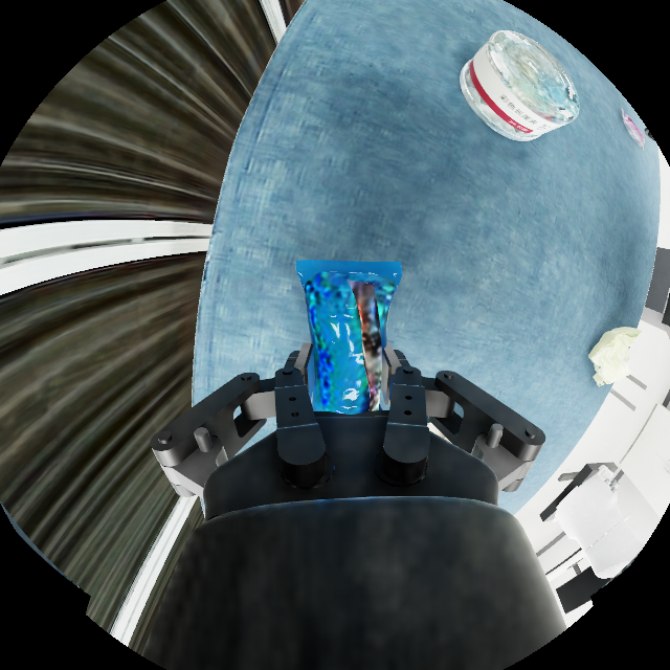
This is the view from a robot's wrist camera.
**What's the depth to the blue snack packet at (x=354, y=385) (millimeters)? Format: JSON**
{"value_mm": 146}

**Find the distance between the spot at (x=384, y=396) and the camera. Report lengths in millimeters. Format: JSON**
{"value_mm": 131}

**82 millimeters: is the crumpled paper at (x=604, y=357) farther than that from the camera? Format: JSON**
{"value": true}

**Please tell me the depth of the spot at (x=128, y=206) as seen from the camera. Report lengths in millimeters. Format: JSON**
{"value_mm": 197}

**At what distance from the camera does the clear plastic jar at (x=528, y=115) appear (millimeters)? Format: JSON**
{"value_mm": 107}

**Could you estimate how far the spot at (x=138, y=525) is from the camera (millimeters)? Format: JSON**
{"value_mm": 243}

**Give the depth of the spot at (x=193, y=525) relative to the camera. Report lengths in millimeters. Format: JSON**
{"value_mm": 426}

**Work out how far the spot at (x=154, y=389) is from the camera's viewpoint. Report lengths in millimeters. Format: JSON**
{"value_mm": 320}

